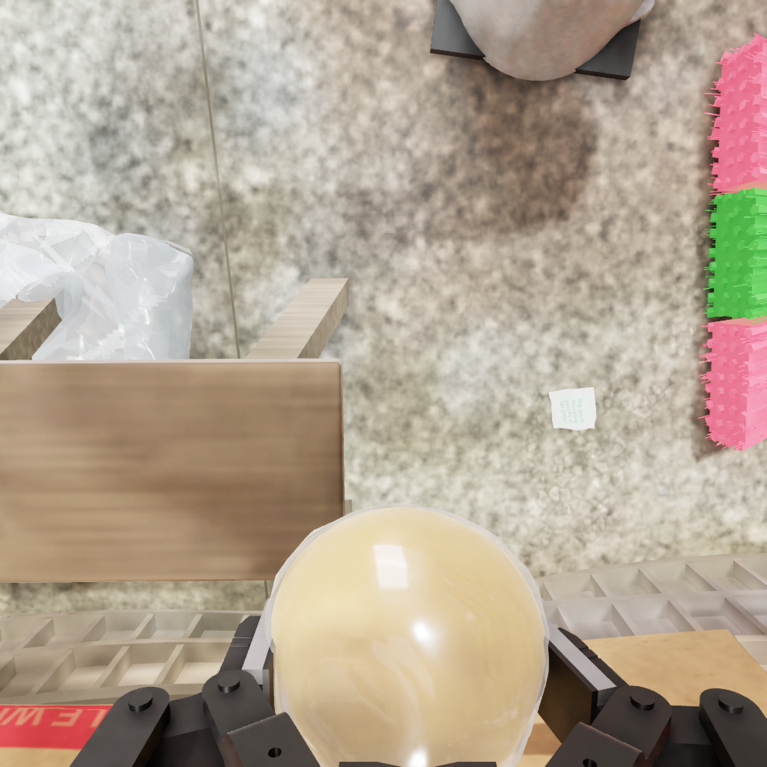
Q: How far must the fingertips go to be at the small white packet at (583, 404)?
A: 0.421 m.
